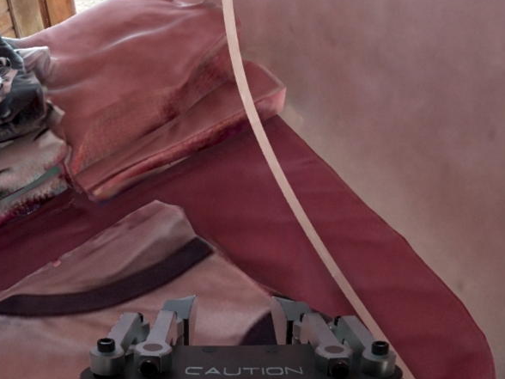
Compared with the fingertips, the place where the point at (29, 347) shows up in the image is lower.
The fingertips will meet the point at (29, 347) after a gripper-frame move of 12.6 cm left, 3.8 cm down and 1.0 cm forward.
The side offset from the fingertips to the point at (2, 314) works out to 14.6 cm left.
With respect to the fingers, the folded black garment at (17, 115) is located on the left.
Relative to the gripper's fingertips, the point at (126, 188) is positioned 8.3 cm left, 5.7 cm up and 11.6 cm forward.
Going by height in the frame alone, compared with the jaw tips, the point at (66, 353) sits lower.
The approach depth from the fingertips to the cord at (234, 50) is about 2.7 cm.
